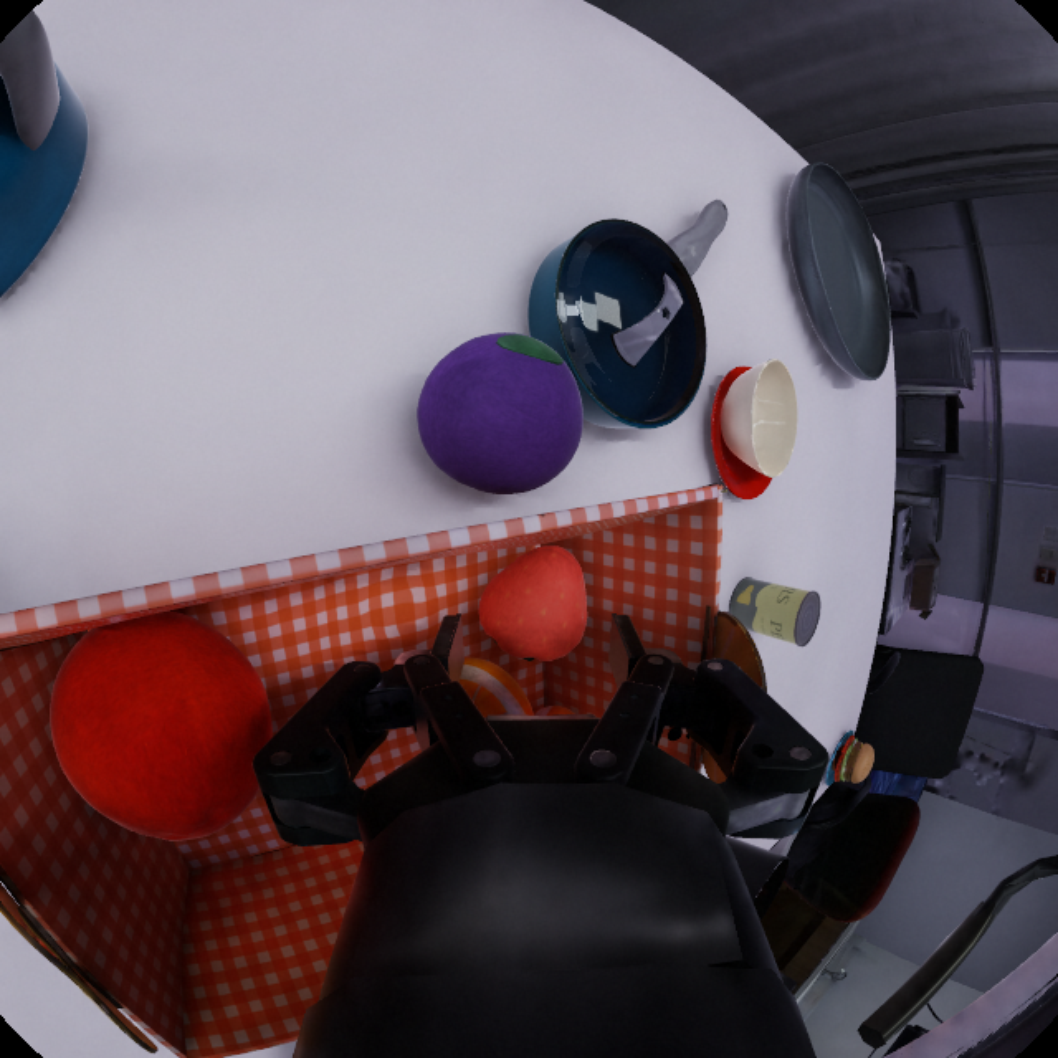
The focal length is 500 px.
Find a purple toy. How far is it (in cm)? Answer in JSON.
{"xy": [518, 410], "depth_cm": 16.8}
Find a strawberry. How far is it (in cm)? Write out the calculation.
Position in the image: (549, 617)
Endpoints: (533, 548), (533, 659)
Apparent size = 659 - 548 = 111 px
True size: about 4.5 cm
Depth = focal length * true size / apparent size = 500 * 4.5 / 111 = 20.3 cm
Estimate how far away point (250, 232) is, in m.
0.15
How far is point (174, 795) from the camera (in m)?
0.10
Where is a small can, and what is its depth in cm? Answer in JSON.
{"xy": [776, 605], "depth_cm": 33.0}
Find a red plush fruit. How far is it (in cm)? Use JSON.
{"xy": [133, 752], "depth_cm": 9.0}
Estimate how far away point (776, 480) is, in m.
0.38
